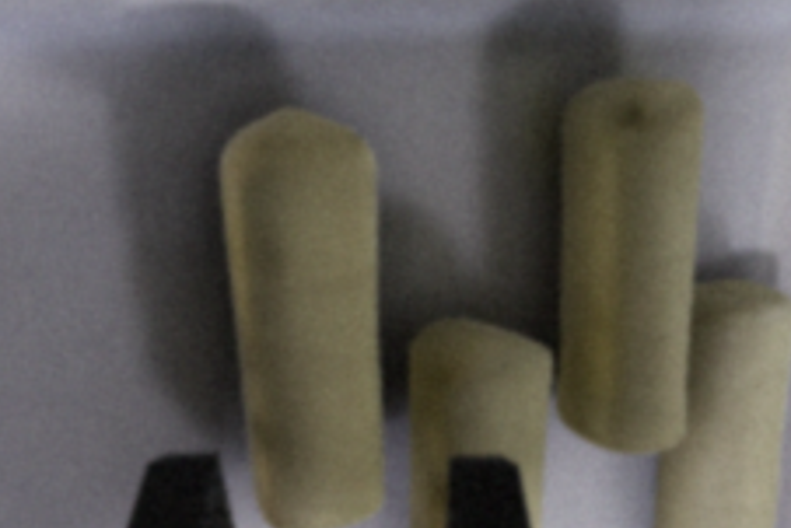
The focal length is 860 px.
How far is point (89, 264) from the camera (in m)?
0.14
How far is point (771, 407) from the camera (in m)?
0.17
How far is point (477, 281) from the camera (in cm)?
16.4
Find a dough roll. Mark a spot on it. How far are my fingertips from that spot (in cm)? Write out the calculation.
Where the fingertips would meet: at (337, 485), depth ≈ 11.5 cm
Dough roll: at (302, 257), depth ≈ 12.7 cm
Ahead = object depth − fingertip depth = 12.7 − 11.5 = 1.2 cm
Right of the fingertips ≈ -0.6 cm
Down from the fingertips ≈ -3.2 cm
Straight-line distance = √(ahead² + right² + down²) = √(1.2² + (-0.6)² + (-3.2)²) = 3.5 cm
